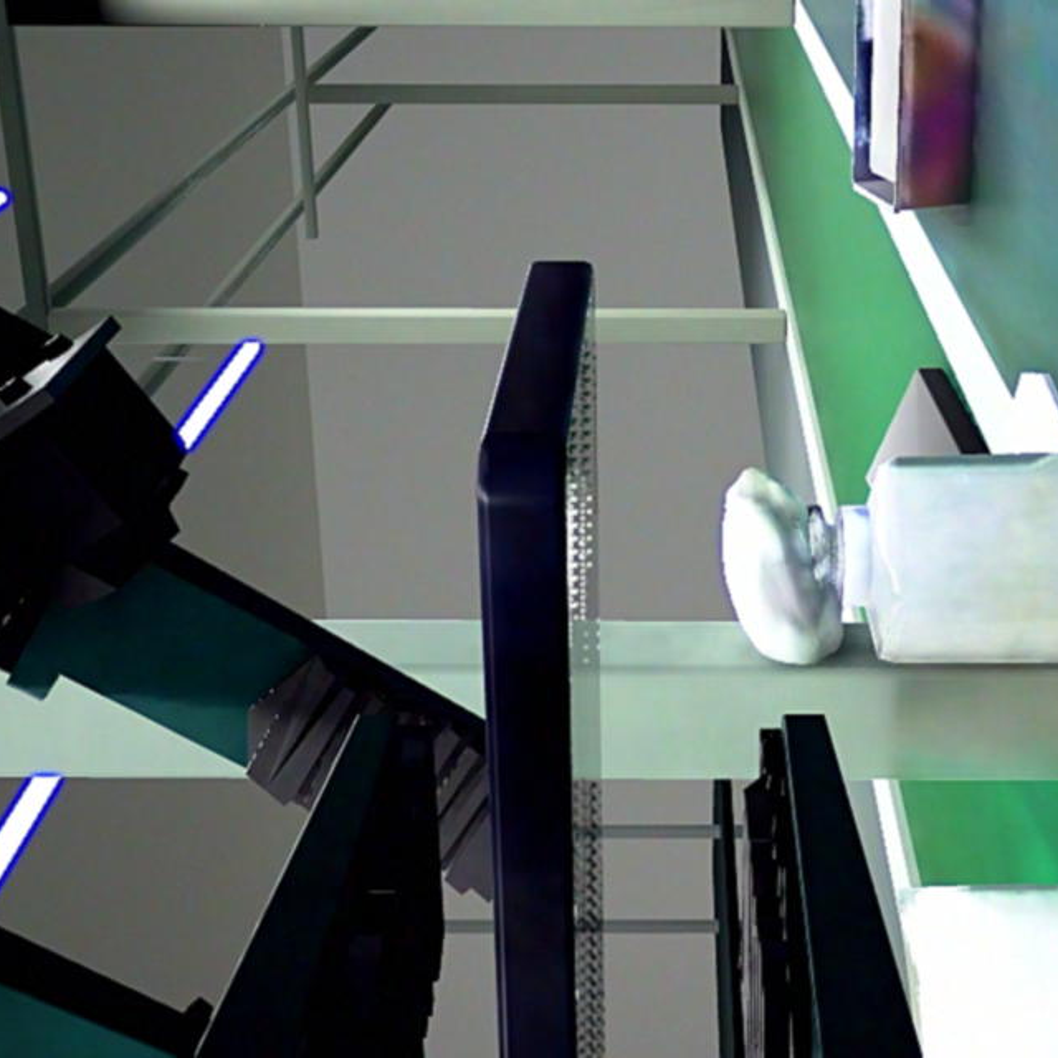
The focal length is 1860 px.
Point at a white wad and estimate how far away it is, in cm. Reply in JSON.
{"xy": [776, 620], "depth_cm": 73.8}
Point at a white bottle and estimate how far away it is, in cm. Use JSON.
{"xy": [939, 534], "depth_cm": 71.7}
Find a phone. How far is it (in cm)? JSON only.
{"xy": [543, 911], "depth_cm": 19.9}
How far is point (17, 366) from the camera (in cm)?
27.7
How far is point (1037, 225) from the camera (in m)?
0.996
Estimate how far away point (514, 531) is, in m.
0.182
